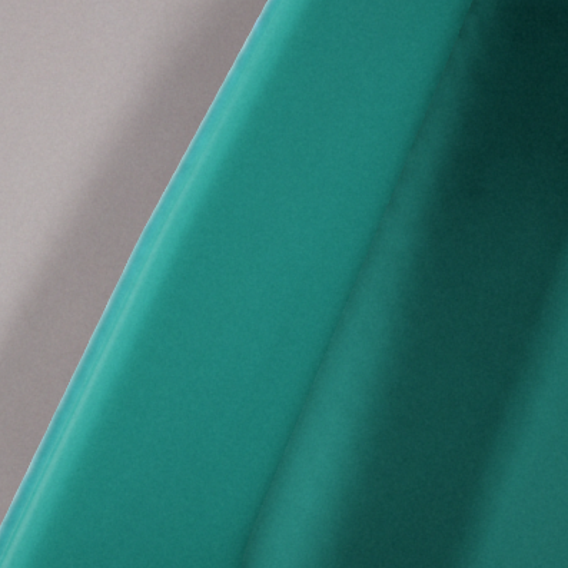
**Tell me the distance from the camera to point (251, 335). Tell me briefly.**
About 419 millimeters from the camera.

**Distance of point (226, 498) from the lens? Tell me briefly.**
About 441 millimeters.

**Estimate how far point (129, 22) lies from point (26, 23) in the physical scene. Tell me briefly.**
About 46 millimeters, straight-line.

